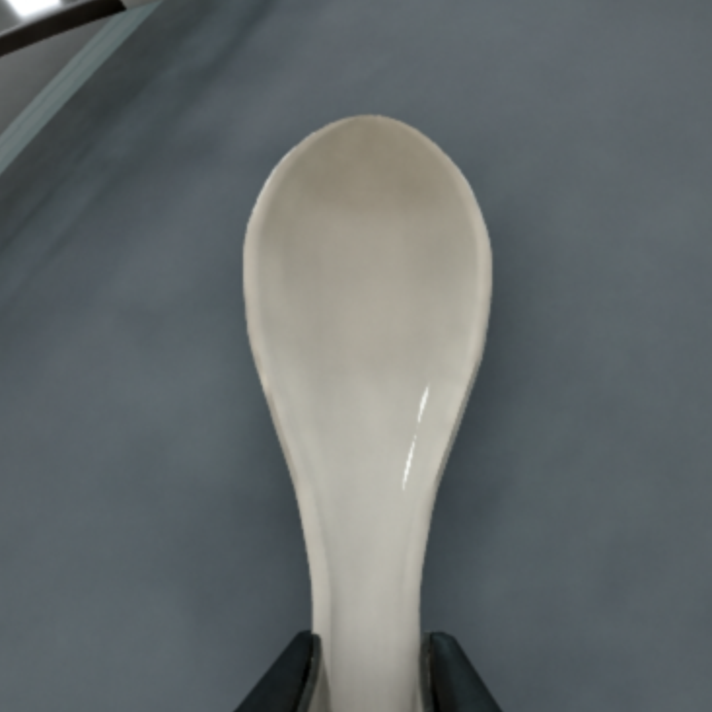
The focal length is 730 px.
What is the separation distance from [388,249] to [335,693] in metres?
0.080

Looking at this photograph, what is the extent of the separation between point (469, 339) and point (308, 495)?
0.038 m

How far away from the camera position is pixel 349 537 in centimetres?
10.3

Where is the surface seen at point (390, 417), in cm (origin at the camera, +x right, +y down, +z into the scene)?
(0.6, 1.0, 11.9)

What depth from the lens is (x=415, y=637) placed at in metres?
0.092

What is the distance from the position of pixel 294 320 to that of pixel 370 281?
17 millimetres

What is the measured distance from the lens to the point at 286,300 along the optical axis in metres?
0.126

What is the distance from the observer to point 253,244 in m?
0.122

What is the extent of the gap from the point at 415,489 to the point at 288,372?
0.094 feet

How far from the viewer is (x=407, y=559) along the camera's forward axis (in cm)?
9.9

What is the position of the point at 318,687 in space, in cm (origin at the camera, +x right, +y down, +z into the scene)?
(-0.5, 3.8, 7.7)

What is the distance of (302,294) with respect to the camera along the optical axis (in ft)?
0.421

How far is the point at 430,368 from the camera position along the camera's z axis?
12.3 cm

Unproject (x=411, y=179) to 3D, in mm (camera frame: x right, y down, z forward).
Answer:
(10, -34, 137)

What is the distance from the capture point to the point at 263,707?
0.070 meters

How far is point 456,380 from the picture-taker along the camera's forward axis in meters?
0.116
